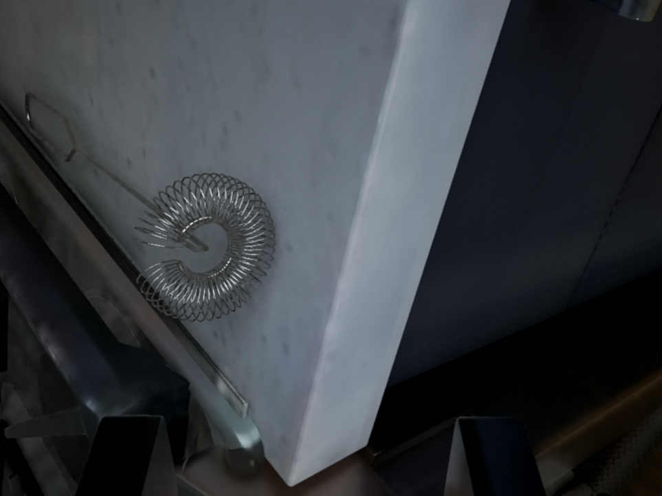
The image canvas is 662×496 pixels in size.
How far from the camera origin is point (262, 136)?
0.738 ft

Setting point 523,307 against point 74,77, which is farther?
point 523,307

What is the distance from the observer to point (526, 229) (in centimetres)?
31.3

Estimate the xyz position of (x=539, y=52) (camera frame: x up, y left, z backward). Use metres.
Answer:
(0.067, -0.071, -0.248)

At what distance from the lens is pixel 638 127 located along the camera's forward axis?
327 mm

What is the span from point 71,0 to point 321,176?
0.594ft

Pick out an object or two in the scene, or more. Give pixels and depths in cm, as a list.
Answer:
- steel whisk (210, 219): 21.6 cm

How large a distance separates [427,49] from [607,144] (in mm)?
168

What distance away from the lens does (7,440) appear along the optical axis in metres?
0.664

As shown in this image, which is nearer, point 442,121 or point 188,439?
point 442,121

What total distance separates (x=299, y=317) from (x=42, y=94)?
0.222 meters

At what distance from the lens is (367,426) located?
27.1cm

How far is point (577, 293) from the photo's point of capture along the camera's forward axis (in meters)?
0.392

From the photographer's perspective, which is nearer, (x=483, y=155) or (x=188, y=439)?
(x=483, y=155)

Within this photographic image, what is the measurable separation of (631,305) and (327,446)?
0.233 m

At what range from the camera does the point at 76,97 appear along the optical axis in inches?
13.26

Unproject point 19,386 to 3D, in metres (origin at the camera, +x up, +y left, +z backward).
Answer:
(-0.127, 0.287, -0.666)

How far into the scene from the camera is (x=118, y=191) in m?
0.320
